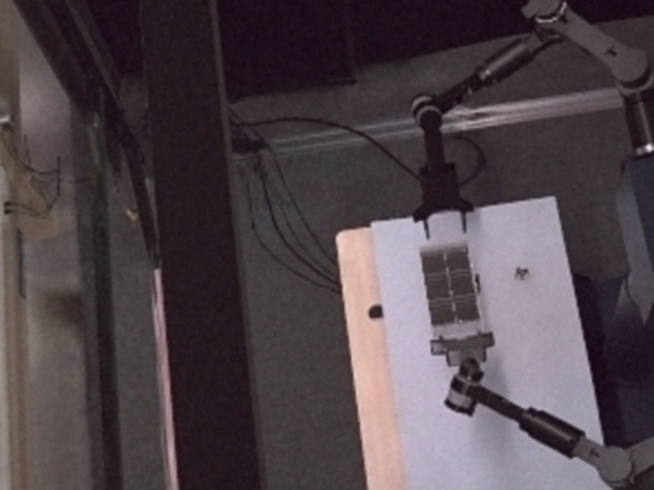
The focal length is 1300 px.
| measured depth of the clear plastic organizer at (440, 268) | 3.36 meters |
| the point at (396, 54) distance from lens | 4.38 meters |
| camera-nearest of the point at (14, 420) and the point at (602, 232) | the point at (14, 420) |
